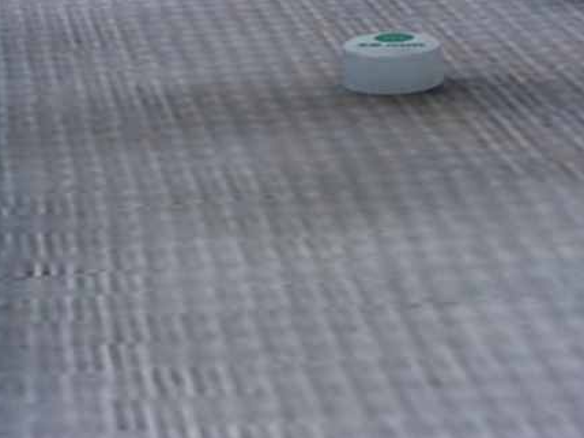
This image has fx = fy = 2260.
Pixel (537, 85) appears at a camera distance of 67.9 centimetres.
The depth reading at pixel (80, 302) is 51.4 centimetres.
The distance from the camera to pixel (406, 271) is 52.4 centimetres.
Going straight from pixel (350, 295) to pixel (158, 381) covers 6.2 centimetres.
